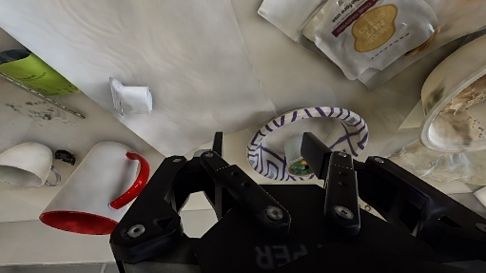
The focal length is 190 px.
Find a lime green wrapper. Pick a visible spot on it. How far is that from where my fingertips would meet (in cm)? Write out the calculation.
Where the fingertips would meet: pixel (262, 139), depth ~ 16.9 cm
Lime green wrapper: pixel (52, 80), depth ~ 19.2 cm
Ahead = object depth - fingertip depth = 19.2 - 16.9 = 2.3 cm
Right of the fingertips ~ -20.8 cm
Down from the fingertips ~ -5.9 cm
Distance = sqrt(ahead**2 + right**2 + down**2) = sqrt(2.3**2 + (-20.8)**2 + (-5.9)**2) = 21.7 cm
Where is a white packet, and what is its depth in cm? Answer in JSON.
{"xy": [356, 26], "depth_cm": 16.1}
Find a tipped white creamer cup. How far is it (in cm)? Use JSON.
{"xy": [133, 97], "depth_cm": 19.2}
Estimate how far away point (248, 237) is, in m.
0.07
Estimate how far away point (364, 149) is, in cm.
31.1
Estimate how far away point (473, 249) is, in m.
0.07
